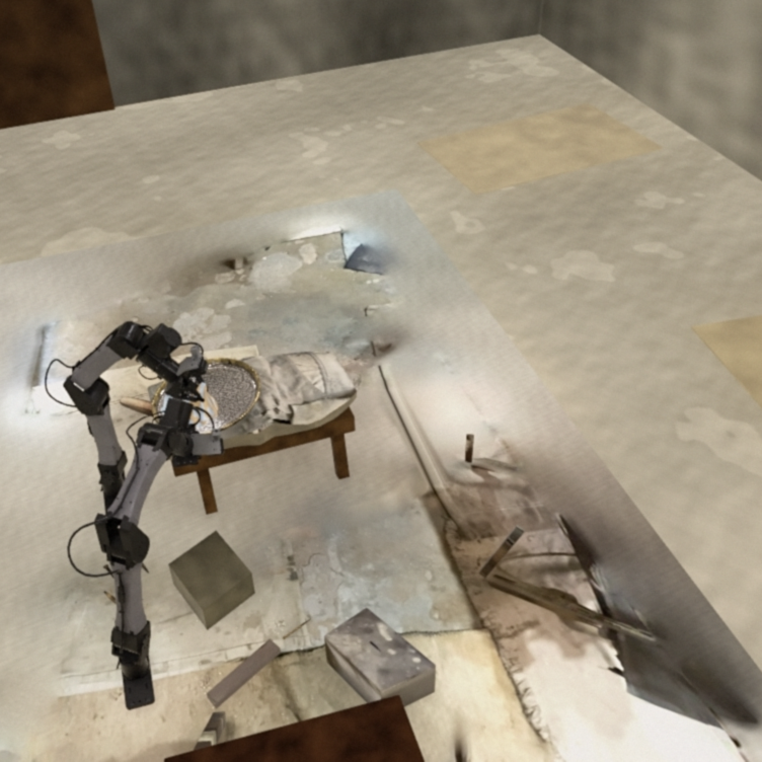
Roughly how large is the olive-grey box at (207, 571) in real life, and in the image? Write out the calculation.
True size ≈ 19.7 cm
Edges: (190, 548), (234, 608)
Size in pixels = √((234 − 190)² + (608 − 548)²) = 74 px
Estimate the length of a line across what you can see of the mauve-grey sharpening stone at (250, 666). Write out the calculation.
True size ≈ 20.8 cm
Edges: (210, 701), (276, 644)
Size in pixels = √((276 − 210)² + (701 − 644)²) = 87 px
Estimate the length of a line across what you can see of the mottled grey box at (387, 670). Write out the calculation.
True size ≈ 23.9 cm
Edges: (341, 624), (417, 700)
Size in pixels = √((417 − 341)² + (700 − 624)²) = 107 px
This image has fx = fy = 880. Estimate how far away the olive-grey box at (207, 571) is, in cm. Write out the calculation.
Depth = focal length × true size ÷ size in pixels = 880 × 19.7 ÷ 74 = 234.3 cm
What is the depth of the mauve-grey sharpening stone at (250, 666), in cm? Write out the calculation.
Depth = focal length × true size ÷ size in pixels = 880 × 20.8 ÷ 87 = 210.4 cm
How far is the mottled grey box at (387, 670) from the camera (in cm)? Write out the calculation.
Depth = focal length × true size ÷ size in pixels = 880 × 23.9 ÷ 107 = 196.6 cm
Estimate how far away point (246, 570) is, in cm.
225.2
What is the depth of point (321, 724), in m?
1.720
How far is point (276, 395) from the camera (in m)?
2.446
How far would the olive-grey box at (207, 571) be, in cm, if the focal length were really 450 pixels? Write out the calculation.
Depth = focal length × true size ÷ size in pixels = 450 × 19.7 ÷ 74 = 119.8 cm
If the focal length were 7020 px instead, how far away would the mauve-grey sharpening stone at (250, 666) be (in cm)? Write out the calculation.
Depth = focal length × true size ÷ size in pixels = 7020 × 20.8 ÷ 87 = 1678.3 cm
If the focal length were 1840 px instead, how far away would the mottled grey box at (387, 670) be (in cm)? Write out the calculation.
Depth = focal length × true size ÷ size in pixels = 1840 × 23.9 ÷ 107 = 411.0 cm
